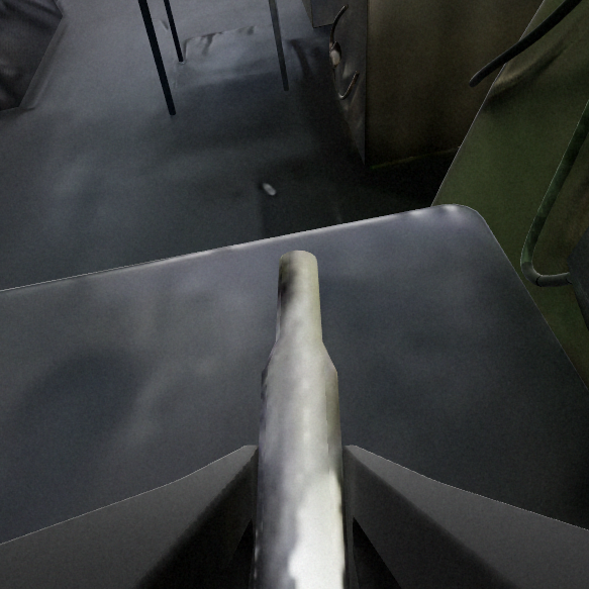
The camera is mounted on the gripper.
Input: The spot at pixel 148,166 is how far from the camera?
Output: Its depth is about 131.0 cm.
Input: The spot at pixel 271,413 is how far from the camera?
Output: Its depth is about 8.0 cm.
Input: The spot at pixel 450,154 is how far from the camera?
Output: Its depth is about 115.0 cm.
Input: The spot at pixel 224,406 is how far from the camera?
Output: Its depth is about 19.0 cm.
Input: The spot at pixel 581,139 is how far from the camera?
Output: Its depth is about 23.8 cm.
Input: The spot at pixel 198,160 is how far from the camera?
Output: Its depth is about 129.3 cm.
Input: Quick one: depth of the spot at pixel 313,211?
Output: Roughly 108.2 cm from the viewpoint.
